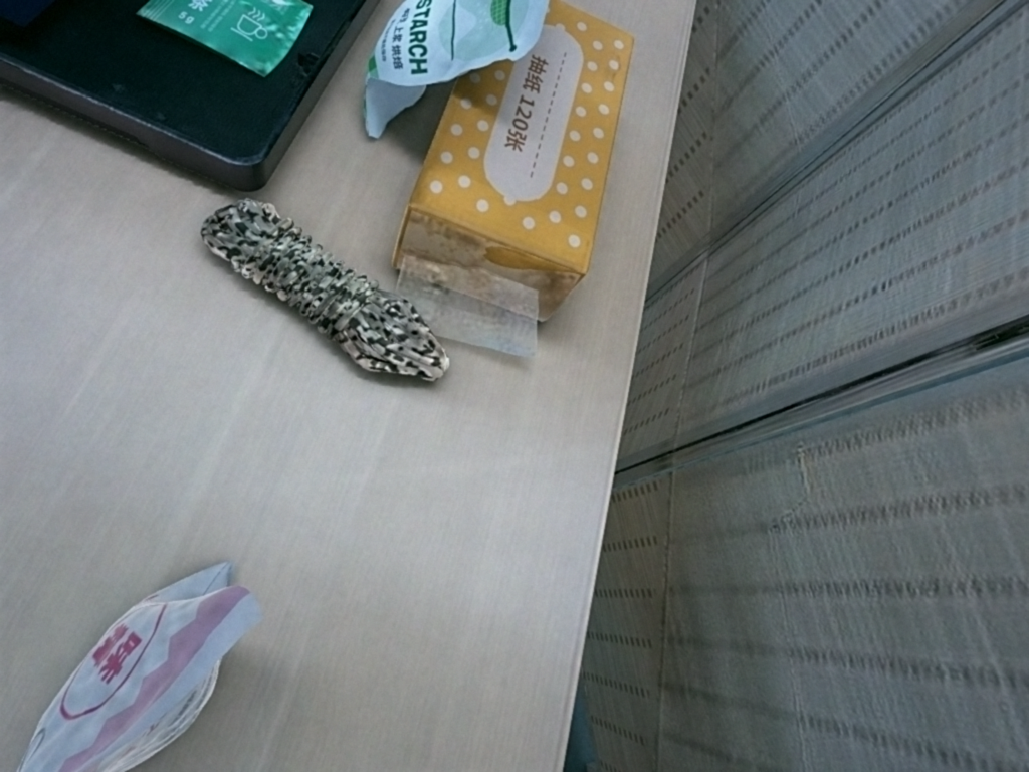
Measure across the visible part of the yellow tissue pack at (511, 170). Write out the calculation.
True size ≈ 12.9 cm
Endpoints: (429, 150), (603, 194)
Size in the image = √((603 - 429)² + (194 - 150)²) = 179 px
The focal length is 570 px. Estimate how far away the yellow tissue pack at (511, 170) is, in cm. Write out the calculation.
Distance = focal length · true size / size in the image = 570 · 12.9 / 179 = 41.1 cm
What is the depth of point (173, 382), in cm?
36.2
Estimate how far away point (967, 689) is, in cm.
44.3
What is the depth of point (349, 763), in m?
0.33
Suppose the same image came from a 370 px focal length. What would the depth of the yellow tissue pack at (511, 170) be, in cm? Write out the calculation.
Distance = focal length · true size / size in the image = 370 · 12.9 / 179 = 26.7 cm
